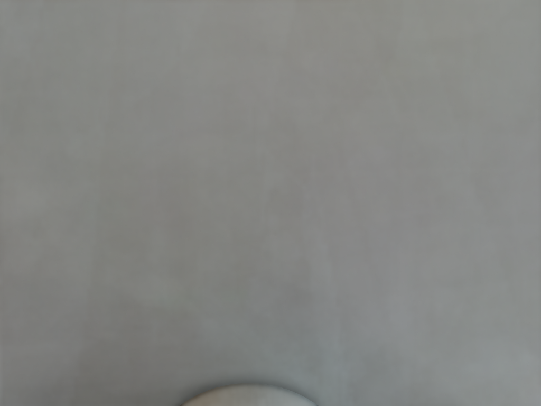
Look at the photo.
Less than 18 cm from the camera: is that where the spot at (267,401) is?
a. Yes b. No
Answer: a
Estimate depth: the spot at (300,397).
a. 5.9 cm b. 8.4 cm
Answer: b
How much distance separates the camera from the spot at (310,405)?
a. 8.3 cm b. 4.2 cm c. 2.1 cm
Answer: a
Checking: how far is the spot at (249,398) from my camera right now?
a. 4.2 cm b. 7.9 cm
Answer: b
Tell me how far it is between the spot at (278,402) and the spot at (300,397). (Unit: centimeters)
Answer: 0.7 cm
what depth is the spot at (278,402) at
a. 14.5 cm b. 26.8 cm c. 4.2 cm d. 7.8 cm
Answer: d
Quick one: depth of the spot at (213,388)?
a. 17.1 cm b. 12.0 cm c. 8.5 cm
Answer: c
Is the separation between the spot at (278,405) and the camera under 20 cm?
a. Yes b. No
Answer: a
